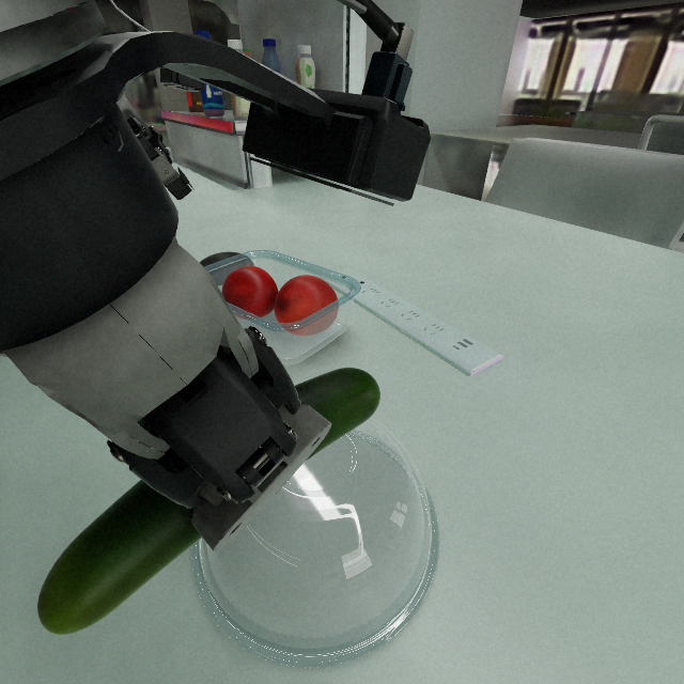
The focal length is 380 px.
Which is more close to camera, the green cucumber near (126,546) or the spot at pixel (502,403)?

the green cucumber near (126,546)

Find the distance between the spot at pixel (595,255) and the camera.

roughly 69.9 cm

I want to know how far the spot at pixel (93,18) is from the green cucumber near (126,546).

roughly 14.4 cm

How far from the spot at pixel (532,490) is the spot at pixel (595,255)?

roughly 58.9 cm

